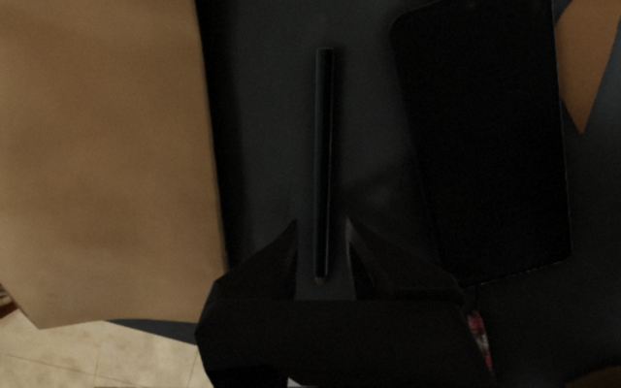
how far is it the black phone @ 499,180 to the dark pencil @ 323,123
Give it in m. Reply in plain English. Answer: A straight line from the black phone @ 499,180 to the dark pencil @ 323,123 would be 0.106 m long.
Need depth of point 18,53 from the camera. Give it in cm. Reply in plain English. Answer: From the lens, point 18,53 is about 14.9 cm away.
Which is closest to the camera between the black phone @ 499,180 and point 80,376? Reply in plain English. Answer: Between the black phone @ 499,180 and point 80,376, the one more in the foreground is the black phone @ 499,180.
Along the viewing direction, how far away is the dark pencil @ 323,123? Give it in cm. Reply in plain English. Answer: From the lens, the dark pencil @ 323,123 is about 16.1 cm away.
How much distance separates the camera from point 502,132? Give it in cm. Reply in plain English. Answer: Point 502,132 is at a depth of 16.1 cm.
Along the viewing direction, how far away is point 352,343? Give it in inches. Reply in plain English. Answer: Along the camera's viewing axis, point 352,343 is 2.8 in out.
